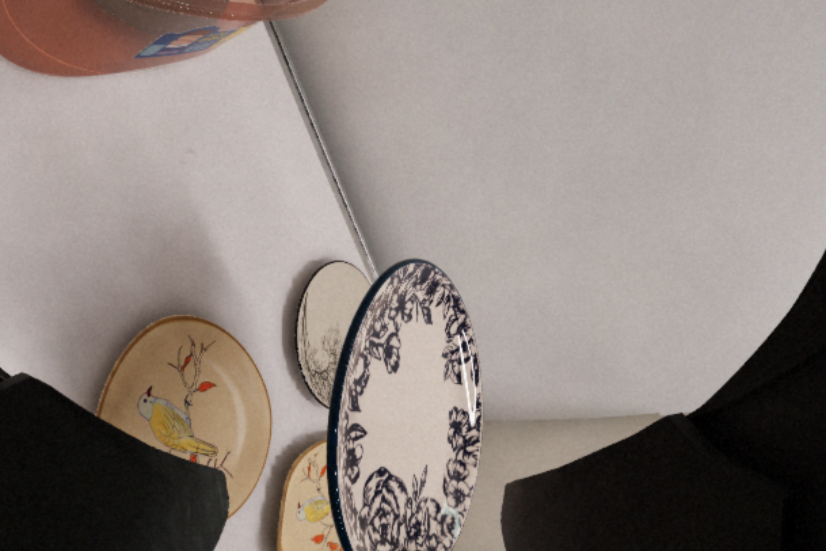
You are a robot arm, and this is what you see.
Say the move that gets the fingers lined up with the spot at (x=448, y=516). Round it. Right: 0.05 m and down: 0.16 m
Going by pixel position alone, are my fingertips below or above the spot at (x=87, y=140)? Below
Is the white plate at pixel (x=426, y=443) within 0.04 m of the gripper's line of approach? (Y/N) N
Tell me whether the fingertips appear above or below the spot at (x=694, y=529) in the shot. Above
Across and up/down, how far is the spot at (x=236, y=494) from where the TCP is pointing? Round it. Left: 0.15 m and down: 0.21 m
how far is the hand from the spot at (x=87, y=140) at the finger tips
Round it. Approximately 0.35 m
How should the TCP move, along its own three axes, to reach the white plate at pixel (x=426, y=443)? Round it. Right: 0.03 m, down: 0.09 m and forward: 0.17 m
